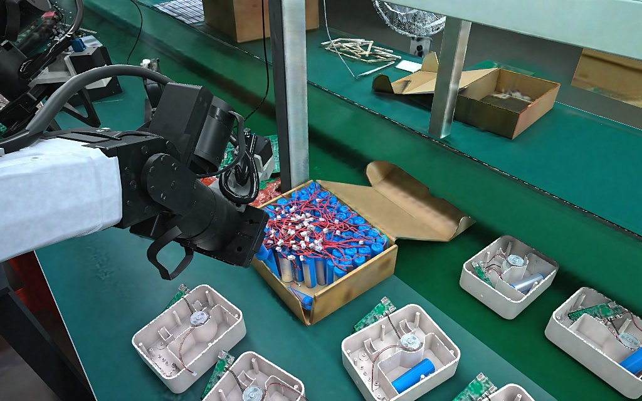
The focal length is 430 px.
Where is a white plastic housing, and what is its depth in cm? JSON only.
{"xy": [395, 340], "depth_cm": 58.1}
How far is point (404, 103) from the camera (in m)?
1.19
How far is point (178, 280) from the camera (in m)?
0.70
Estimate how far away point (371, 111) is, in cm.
115.9
